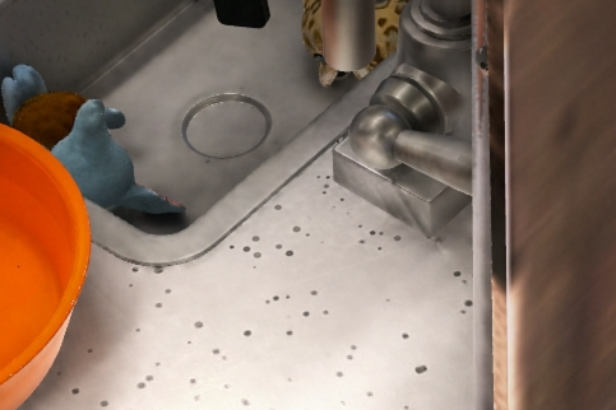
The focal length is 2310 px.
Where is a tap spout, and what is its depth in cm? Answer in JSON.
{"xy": [359, 36], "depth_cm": 78.2}
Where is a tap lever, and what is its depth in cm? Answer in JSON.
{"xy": [381, 131], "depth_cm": 86.8}
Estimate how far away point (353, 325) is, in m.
0.874
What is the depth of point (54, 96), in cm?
102.4
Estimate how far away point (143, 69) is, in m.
1.078
